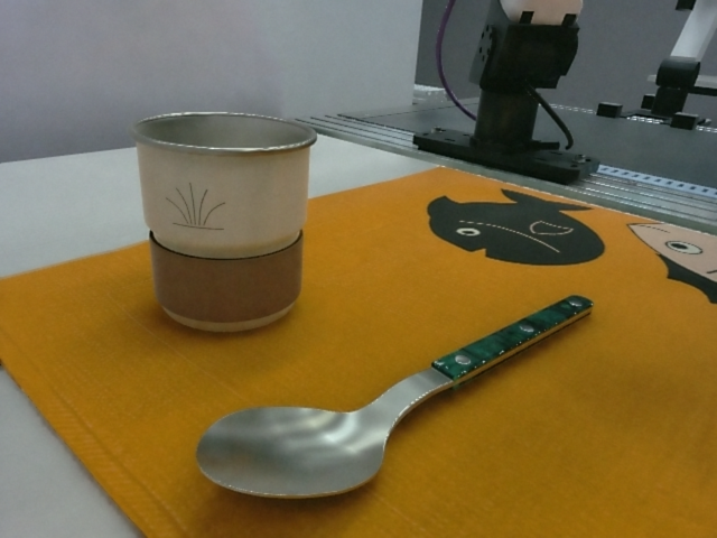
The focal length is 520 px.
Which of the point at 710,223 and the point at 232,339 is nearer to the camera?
the point at 232,339

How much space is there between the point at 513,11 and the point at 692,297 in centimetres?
30.4

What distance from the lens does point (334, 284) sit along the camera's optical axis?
0.927ft

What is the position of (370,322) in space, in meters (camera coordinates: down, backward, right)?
(0.025, -0.247, 0.006)

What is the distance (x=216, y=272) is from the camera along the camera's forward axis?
0.216 meters

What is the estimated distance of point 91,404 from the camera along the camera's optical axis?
0.609 ft

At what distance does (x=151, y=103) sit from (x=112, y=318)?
1.432ft

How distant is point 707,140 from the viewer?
2.566ft

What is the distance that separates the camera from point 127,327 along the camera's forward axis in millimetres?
231

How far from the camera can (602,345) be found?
246mm

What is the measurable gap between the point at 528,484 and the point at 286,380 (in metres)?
0.093

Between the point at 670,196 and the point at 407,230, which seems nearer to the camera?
the point at 407,230

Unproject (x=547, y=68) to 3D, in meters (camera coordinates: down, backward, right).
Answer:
(-0.193, -0.507, 0.182)

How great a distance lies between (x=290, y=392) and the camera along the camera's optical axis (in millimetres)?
197

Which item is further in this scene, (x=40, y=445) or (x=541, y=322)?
(x=541, y=322)

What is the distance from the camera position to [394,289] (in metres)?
0.279
